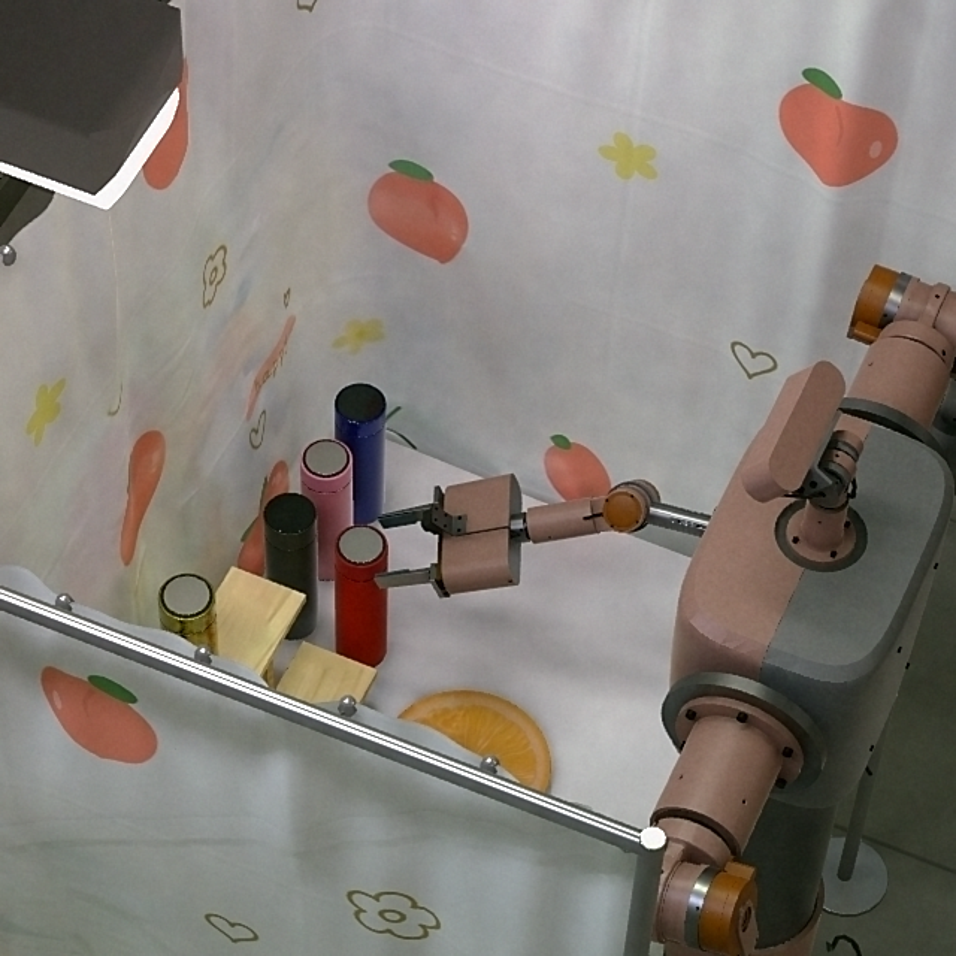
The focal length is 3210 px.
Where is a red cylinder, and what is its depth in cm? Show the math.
Position in the image: (362, 551)
Endpoints: (361, 524), (361, 582)
Apparent size = 582 − 524 = 58 px
True size ≈ 6.9 cm
Depth = focal length × true size ÷ apparent size = 3210 × 6.9 ÷ 58 = 381.9 cm
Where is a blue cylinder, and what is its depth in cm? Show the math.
Position in the image: (351, 402)
Endpoints: (360, 382), (360, 437)
Apparent size = 437 − 382 = 55 px
True size ≈ 7.0 cm
Depth = focal length × true size ÷ apparent size = 3210 × 7.0 ÷ 55 = 408.5 cm
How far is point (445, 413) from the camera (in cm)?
413.8
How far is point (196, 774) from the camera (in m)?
2.885
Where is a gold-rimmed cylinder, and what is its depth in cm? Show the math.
Position in the image: (181, 601)
Endpoints: (187, 573), (187, 634)
Apparent size = 634 − 573 = 61 px
True size ≈ 6.9 cm
Depth = focal length × true size ÷ apparent size = 3210 × 6.9 ÷ 61 = 363.1 cm
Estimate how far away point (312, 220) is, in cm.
383.3
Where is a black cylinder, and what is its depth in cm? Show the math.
Position in the image: (293, 514)
Endpoints: (289, 492), (289, 551)
Apparent size = 551 − 492 = 59 px
True size ≈ 7.1 cm
Depth = focal length × true size ÷ apparent size = 3210 × 7.1 ÷ 59 = 386.3 cm
